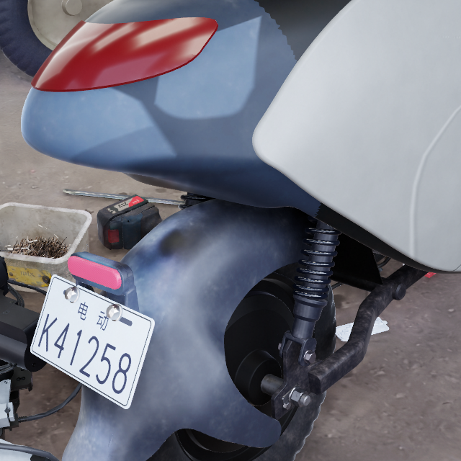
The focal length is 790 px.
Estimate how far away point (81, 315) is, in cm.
83.8
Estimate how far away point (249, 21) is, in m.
0.76
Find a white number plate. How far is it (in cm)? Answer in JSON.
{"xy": [79, 323], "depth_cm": 83.8}
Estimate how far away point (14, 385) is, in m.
1.05
